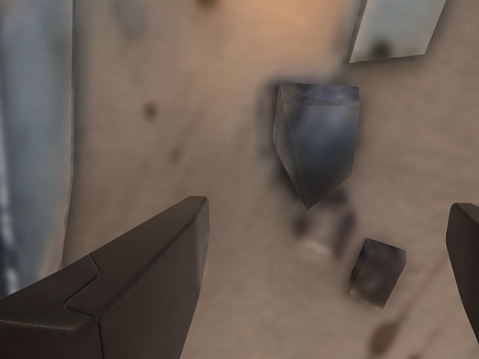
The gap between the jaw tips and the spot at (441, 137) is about 7.4 centimeters.
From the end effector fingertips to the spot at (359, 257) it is 7.5 centimeters.
